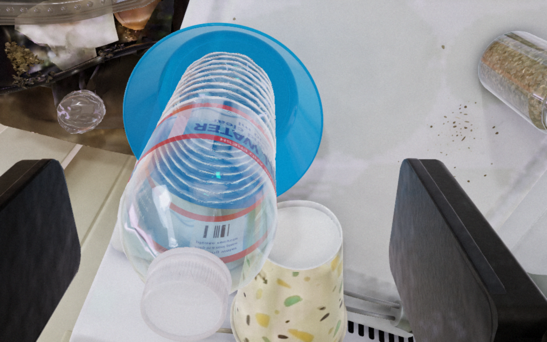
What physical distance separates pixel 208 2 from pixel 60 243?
0.244 m

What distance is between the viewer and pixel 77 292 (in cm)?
45.6

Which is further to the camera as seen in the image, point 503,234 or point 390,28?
point 503,234

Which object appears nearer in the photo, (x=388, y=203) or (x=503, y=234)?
(x=388, y=203)

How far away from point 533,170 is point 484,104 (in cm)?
7.3

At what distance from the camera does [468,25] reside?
0.302m

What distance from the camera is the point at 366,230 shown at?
379 millimetres

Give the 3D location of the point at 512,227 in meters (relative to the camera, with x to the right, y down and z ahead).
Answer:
(0.219, 0.052, 0.433)

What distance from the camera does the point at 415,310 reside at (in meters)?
0.070

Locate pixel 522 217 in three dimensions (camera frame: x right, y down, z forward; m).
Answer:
(0.226, 0.042, 0.428)

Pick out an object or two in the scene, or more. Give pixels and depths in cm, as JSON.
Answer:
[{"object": "water bottle", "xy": [191, 157], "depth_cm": 17.1}, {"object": "potato masher", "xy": [397, 308], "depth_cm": 39.6}]

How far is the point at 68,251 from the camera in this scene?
8.0cm

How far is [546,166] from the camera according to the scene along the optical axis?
354 mm

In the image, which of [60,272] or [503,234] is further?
[503,234]

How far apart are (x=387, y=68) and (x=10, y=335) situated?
0.951ft

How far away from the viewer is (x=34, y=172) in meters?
0.070

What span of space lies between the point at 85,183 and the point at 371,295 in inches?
15.60

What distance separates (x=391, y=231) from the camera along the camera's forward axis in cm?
8.4
